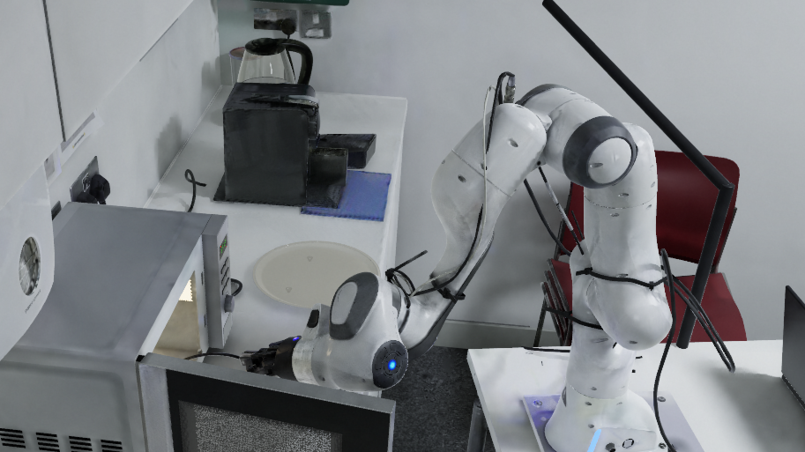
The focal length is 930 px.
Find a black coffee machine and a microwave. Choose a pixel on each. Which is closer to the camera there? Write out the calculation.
Black coffee machine: pixel (265, 125), depth: about 209.6 cm
Microwave: pixel (104, 365), depth: about 129.3 cm
Comparison: 129.3 < 209.6
Closer to the camera: microwave
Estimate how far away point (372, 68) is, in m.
2.76
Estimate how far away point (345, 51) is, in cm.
274.6
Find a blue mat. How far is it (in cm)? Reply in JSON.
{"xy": [360, 197], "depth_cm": 224.3}
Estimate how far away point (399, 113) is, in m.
2.71
